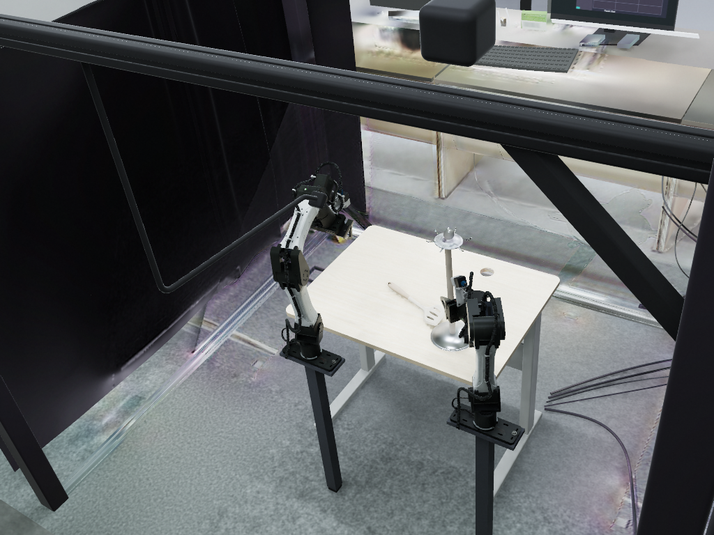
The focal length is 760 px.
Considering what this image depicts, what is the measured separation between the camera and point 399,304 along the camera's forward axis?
2.697 metres

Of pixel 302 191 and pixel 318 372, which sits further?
pixel 318 372

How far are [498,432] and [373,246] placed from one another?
103.9 centimetres

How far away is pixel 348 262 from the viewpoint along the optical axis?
2.920 m

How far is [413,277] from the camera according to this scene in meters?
2.809

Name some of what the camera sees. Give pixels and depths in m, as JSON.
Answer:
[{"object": "slotted spatula", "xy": [398, 290], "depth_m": 2.731}]

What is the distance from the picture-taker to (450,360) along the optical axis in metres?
2.453

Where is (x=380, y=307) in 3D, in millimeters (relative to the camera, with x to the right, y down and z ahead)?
(82, 141, 2692)

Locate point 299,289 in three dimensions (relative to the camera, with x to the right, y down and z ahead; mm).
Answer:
(-169, 65, 2252)

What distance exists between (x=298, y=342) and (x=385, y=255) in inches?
22.56

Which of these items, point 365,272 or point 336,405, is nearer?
point 365,272

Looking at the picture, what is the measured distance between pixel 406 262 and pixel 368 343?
0.451 metres

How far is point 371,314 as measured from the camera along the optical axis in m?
2.667

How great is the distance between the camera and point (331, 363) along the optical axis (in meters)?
2.454

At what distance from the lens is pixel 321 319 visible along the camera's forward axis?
96.45 inches

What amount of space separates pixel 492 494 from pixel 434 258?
2.964 ft

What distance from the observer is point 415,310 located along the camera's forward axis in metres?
2.662

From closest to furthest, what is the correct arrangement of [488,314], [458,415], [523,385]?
[488,314]
[458,415]
[523,385]
